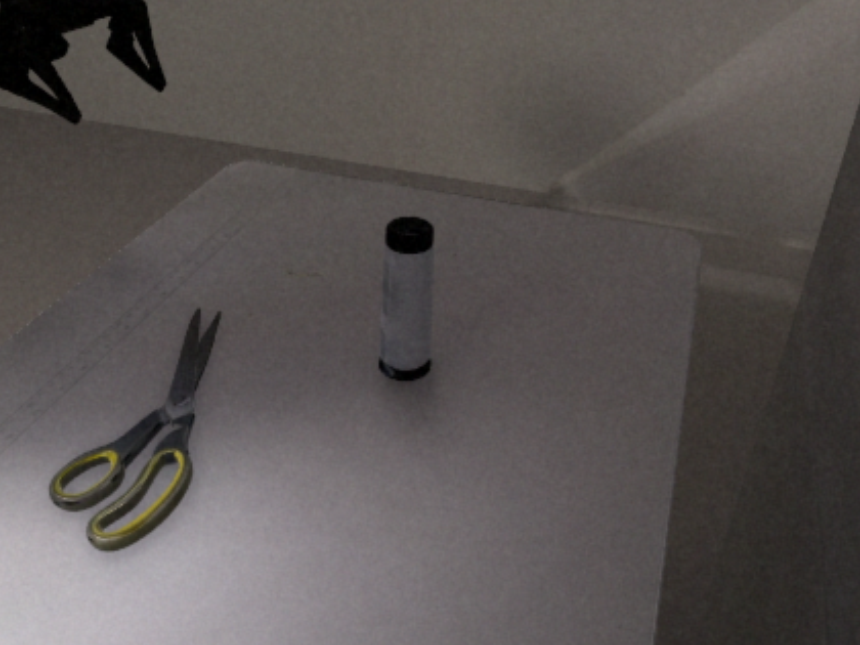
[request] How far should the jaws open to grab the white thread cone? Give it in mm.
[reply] 39 millimetres.
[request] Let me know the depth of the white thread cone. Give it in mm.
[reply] 628 millimetres.
